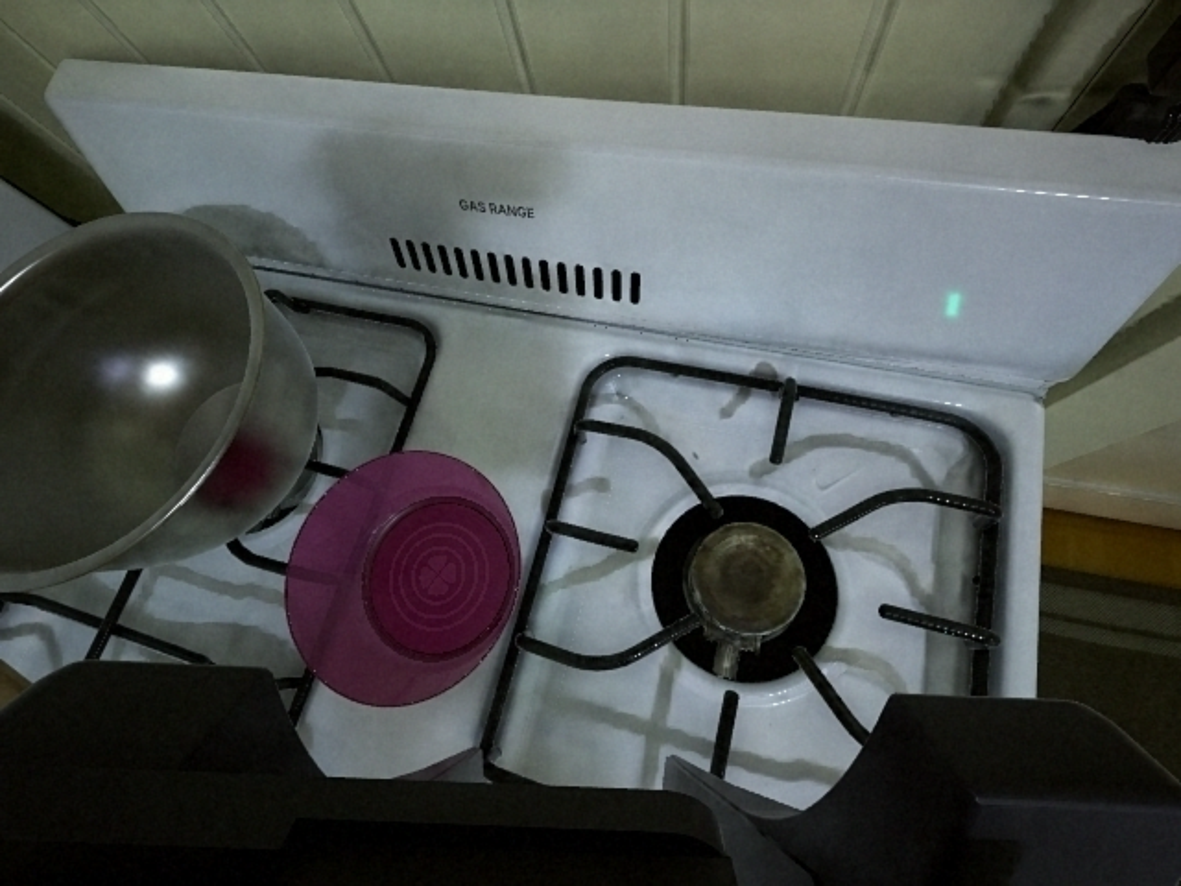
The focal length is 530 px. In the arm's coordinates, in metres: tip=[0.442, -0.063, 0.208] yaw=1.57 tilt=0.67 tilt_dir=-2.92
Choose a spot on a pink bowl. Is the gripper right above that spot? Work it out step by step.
Pink bowl: pixel (412, 578)
Where the gripper would land: (623, 690)
Gap right in the image ≈ -0.119 m
Gap up in the image ≈ 0.054 m
Image right, in the arm's axes = (cos(yaw), sin(yaw)) = (cos(1.57), sin(1.57)) = (0.001, 1.000)
Image up, in the arm's axes = (-sin(yaw), cos(yaw)) = (-1.000, 0.001)
Move = gap right × image right + gap up × image up = -0.119 × (0.001, 1.000) + 0.054 × (-1.000, 0.001) = (-0.054, -0.119) m
Target = tip + move = (0.442, -0.063) + (-0.054, -0.119) = (0.388, -0.182) m
Distance to move = √((-0.054)² + (-0.119)²) = 0.131 m
Lined up (within 0.02 m)? 0.131 ≥ 0.02, so no
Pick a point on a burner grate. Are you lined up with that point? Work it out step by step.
Burner grate: pixel (984, 639)
Where the gripper would land: (623, 690)
Gap right in the image ≈ 0.160 m
Gap up in the image ≈ 0.035 m
Image right, in the arm's axes = (cos(yaw), sin(yaw)) = (cos(1.57), sin(1.57)) = (0.001, 1.000)
Image up, in the arm's axes = (-sin(yaw), cos(yaw)) = (-1.000, 0.001)
Move = gap right × image right + gap up × image up = 0.160 × (0.001, 1.000) + 0.035 × (-1.000, 0.001) = (-0.035, 0.160) m
Target = tip + move = (0.442, -0.063) + (-0.035, 0.160) = (0.407, 0.097) m
Distance to move = √((-0.035)² + 0.160²) = 0.164 m
Lined up (within 0.02 m)? 0.164 ≥ 0.02, so no
